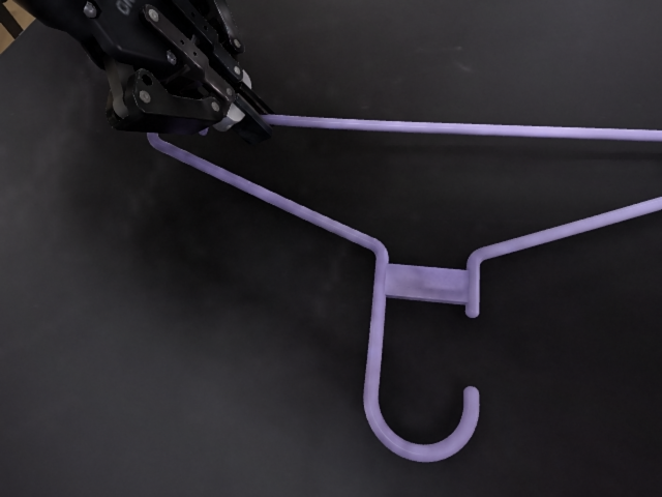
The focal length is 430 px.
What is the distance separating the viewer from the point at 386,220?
0.290m

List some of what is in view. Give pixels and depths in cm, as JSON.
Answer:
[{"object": "light purple coat hanger", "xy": [449, 287], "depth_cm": 22.7}]

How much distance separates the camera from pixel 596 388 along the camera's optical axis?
0.229m

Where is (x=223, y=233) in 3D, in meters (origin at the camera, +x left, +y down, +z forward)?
(0.074, -0.010, 0.296)

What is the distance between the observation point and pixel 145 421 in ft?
0.793

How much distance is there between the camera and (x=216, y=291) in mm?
276

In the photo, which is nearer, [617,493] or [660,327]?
[617,493]

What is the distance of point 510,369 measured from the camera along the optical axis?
0.779 ft

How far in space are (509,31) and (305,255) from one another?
0.268 meters

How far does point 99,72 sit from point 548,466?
1.486 feet

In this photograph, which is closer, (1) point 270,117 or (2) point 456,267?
(2) point 456,267

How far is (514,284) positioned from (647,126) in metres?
0.165

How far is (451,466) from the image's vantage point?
0.715 feet

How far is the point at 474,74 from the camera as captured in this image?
1.137 feet

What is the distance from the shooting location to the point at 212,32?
10.02 inches

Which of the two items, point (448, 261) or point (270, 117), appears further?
point (270, 117)

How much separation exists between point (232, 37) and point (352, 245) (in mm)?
154

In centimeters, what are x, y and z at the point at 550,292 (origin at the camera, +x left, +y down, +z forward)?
(-13.2, 2.6, 25.6)
